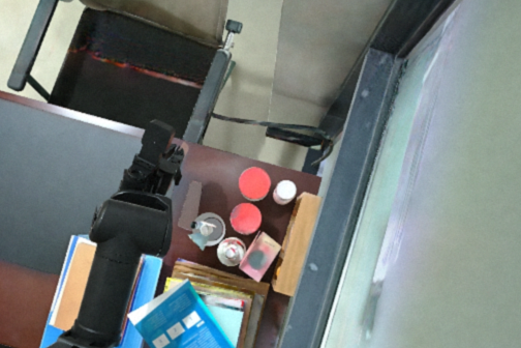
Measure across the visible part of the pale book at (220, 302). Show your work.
Real size ≈ 8.1 cm
Opposite edges: (200, 298), (240, 306)
Apparent size = √((240 − 200)² + (306 − 298)²) = 41 px
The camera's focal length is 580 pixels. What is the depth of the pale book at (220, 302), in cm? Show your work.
Distance = focal length × real size ÷ apparent size = 580 × 8.1 ÷ 41 = 114.6 cm
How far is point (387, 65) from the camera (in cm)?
103.6
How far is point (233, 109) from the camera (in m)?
2.210
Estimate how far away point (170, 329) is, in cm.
112.5
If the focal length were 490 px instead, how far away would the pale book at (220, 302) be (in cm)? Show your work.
Distance = focal length × real size ÷ apparent size = 490 × 8.1 ÷ 41 = 96.8 cm
